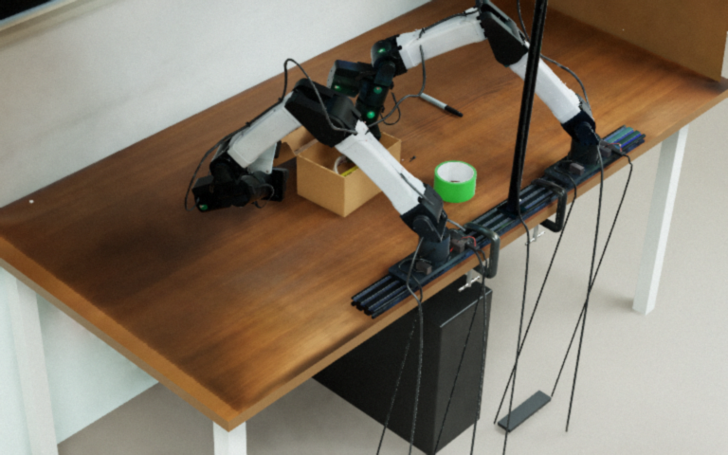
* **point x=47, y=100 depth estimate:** 3.01 meters
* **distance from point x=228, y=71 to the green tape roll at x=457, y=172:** 0.62 meters
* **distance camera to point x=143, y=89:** 3.20 meters
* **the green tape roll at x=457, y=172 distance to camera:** 3.16 meters
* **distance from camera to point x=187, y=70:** 3.28 meters
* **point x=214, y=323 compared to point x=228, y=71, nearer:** Point x=214, y=323
